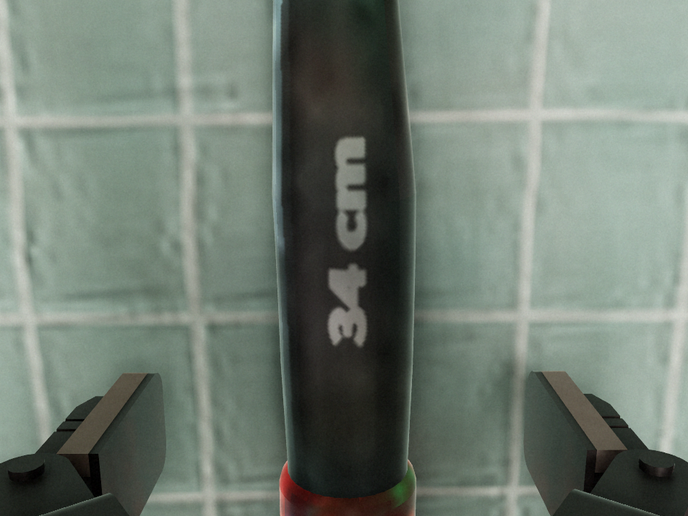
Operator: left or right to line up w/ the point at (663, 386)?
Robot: Right
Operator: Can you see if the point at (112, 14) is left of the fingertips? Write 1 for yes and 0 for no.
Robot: 1
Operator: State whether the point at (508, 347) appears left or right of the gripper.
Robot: Right
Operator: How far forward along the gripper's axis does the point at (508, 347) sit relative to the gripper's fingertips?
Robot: Around 1.9 centimetres
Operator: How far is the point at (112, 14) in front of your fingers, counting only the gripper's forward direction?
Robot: Around 1.9 centimetres
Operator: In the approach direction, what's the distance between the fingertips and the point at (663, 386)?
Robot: Around 2.0 centimetres
